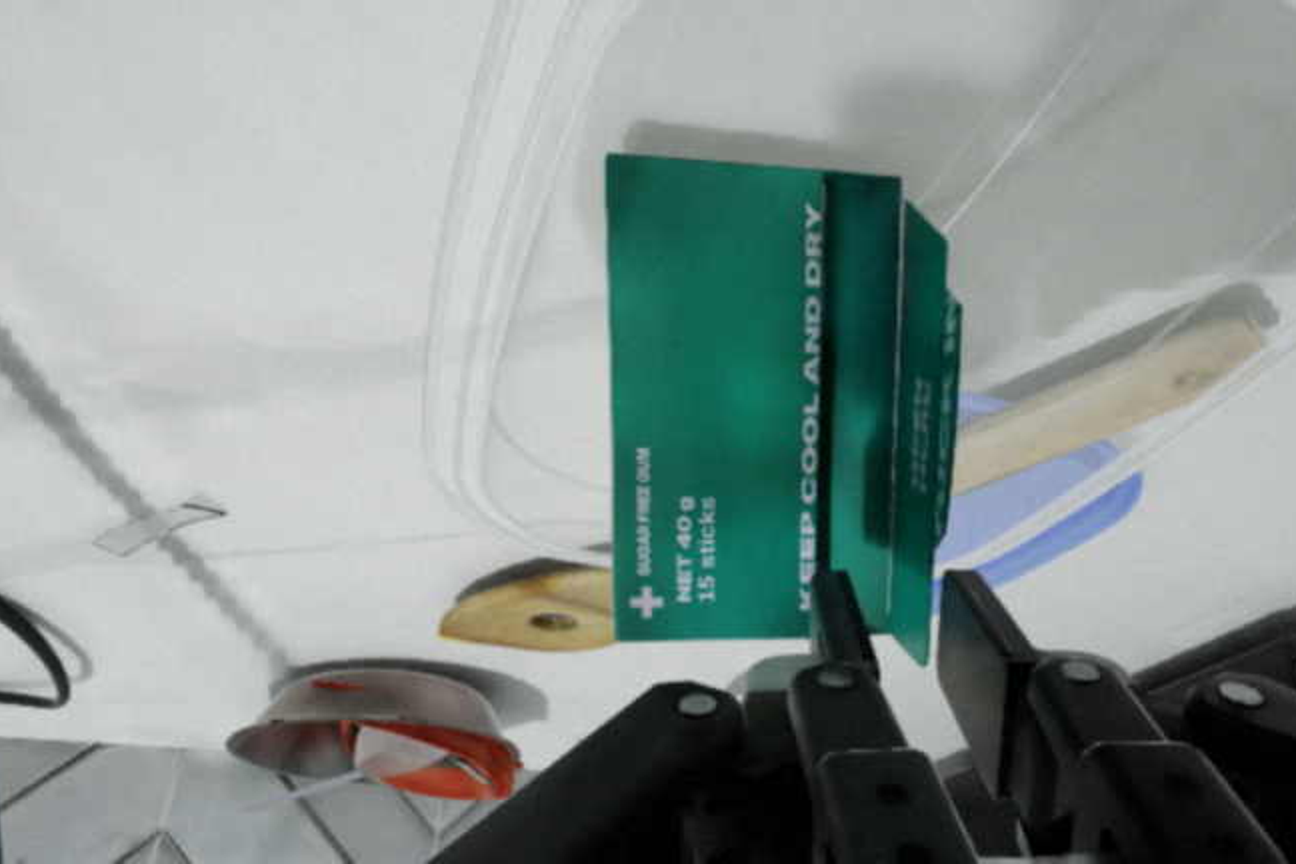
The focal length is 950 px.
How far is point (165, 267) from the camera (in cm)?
20.8
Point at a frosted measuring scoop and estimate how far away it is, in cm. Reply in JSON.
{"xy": [377, 747], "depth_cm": 44.8}
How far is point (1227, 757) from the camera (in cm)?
11.4
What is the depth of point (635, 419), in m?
0.175
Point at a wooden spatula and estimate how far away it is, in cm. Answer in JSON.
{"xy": [581, 589], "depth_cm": 32.7}
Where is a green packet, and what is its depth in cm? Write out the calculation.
Pixel: (785, 319)
Opposite edges: (755, 639), (789, 166)
Span in the image = √((789 − 755)² + (639 − 166)²) = 474 px
Actual span ≈ 9.1 cm
Distance from the camera = focal length × actual span / span in the image = 950 × 9.1 / 474 = 18.2 cm
